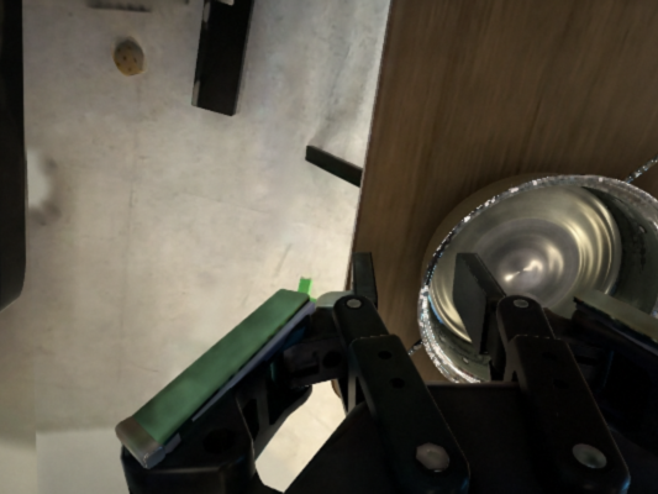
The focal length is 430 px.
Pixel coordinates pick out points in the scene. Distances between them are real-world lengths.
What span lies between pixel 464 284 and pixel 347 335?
0.063 meters

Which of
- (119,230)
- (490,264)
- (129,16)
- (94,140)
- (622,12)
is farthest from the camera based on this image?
(119,230)

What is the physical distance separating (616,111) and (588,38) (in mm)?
30

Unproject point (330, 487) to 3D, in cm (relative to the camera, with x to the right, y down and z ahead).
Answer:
(0.0, 4.0, 7.3)

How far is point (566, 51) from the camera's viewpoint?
0.513 ft

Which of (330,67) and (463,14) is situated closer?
(463,14)

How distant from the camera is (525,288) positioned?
193 mm

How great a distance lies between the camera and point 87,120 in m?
0.875

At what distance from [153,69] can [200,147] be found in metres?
0.164

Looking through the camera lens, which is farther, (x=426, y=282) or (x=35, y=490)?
(x=35, y=490)

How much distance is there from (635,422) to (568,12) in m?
0.134

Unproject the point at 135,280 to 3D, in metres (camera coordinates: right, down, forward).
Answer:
(-0.450, 0.079, 1.013)

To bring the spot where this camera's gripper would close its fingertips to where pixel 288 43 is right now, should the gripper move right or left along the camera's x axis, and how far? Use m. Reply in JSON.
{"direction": "left", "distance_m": 0.108}

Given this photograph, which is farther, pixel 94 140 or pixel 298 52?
pixel 94 140

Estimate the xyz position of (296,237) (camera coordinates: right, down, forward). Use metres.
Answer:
(-0.070, -0.020, 0.953)

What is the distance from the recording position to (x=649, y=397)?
0.102 m

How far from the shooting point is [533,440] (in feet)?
0.265

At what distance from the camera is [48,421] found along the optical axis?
1.196 meters

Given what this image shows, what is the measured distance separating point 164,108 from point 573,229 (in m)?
0.843

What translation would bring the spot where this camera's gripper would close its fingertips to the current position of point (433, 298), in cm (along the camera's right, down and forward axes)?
(1.5, 1.4, 2.7)

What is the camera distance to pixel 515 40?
0.510ft

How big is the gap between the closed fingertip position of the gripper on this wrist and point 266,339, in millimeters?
83

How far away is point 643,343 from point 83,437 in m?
1.436

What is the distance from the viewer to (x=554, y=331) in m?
0.119

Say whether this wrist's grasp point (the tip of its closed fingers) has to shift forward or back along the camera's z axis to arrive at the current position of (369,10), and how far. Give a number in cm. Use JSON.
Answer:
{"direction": "forward", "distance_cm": 60.7}

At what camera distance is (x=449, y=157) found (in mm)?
173

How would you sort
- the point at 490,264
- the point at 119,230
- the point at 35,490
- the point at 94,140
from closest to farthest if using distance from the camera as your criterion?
the point at 490,264 → the point at 94,140 → the point at 119,230 → the point at 35,490
